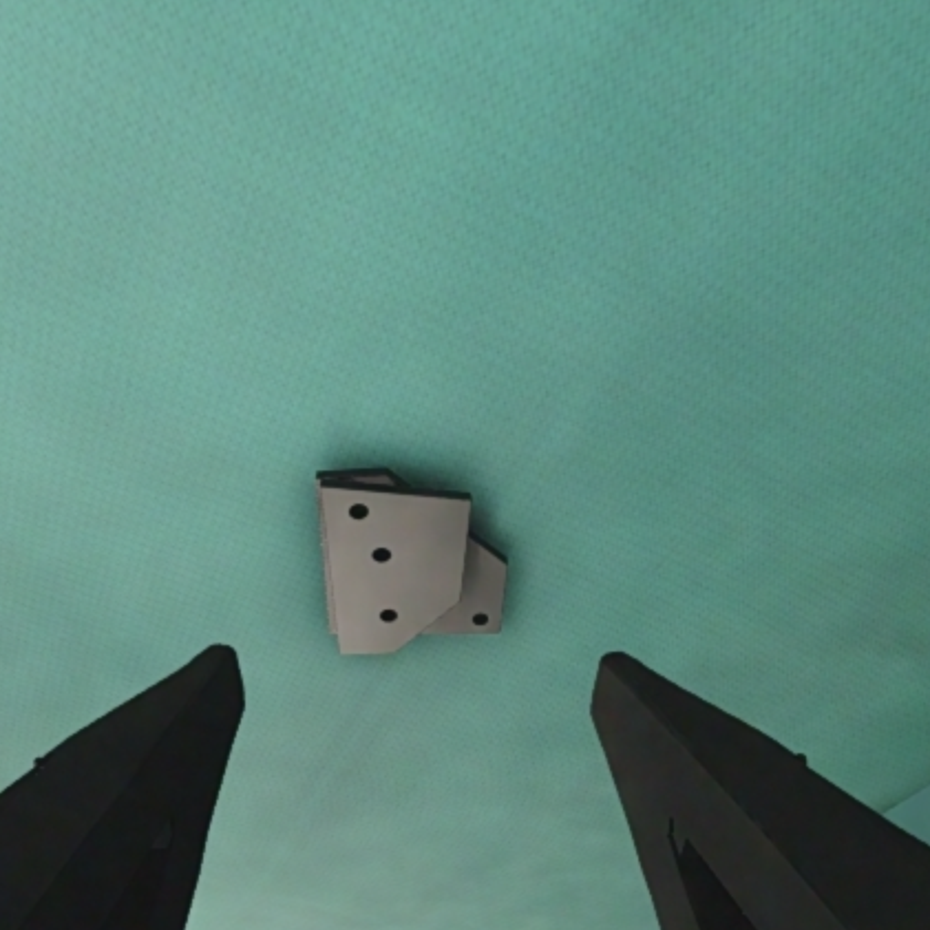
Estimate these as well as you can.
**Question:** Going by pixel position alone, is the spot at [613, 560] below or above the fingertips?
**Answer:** above

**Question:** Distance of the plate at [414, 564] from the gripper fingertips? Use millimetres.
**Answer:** 83 millimetres

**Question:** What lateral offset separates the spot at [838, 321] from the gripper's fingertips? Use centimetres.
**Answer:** right by 9.9 centimetres

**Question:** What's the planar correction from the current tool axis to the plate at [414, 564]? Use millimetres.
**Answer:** right by 3 millimetres, then down by 17 millimetres

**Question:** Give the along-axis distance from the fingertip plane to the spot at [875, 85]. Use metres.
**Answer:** 0.066 metres

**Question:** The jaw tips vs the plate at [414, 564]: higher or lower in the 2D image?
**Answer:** lower

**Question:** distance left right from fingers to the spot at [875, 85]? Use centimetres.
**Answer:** right by 8.8 centimetres

